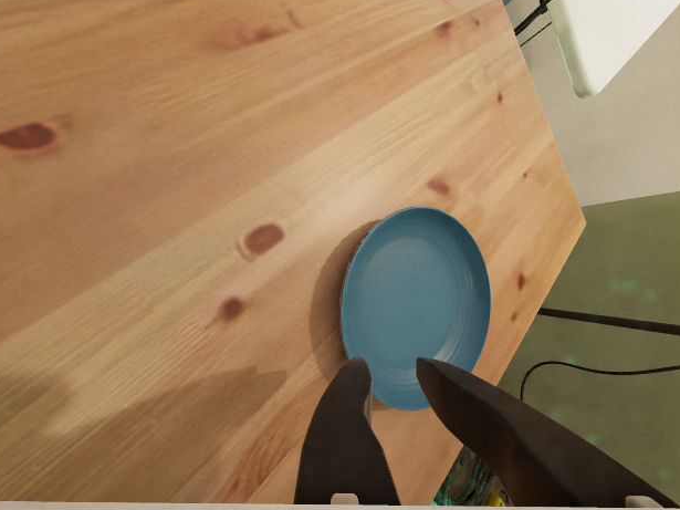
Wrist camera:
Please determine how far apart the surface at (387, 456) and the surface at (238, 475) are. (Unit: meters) 0.143 m
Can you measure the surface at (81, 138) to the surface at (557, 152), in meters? 0.618 m
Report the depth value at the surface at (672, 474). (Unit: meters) 0.543 m
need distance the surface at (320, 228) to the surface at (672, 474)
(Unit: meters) 0.979 m
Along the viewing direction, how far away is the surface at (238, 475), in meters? 0.182 m
